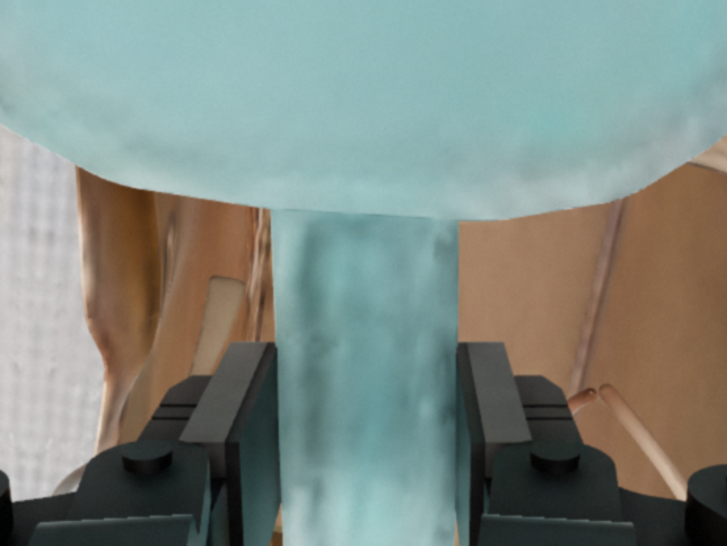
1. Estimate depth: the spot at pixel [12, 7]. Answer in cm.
Roughly 14.3 cm from the viewpoint.
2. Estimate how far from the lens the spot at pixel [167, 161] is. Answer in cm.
Around 14.4 cm.
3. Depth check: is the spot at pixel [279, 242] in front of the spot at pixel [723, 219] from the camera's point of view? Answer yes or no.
yes
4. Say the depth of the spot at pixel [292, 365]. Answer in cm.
I'd say 14.7 cm.
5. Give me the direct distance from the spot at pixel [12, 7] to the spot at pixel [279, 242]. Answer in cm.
I get 4.6 cm.
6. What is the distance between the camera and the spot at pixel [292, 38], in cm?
Estimated at 14.2 cm.
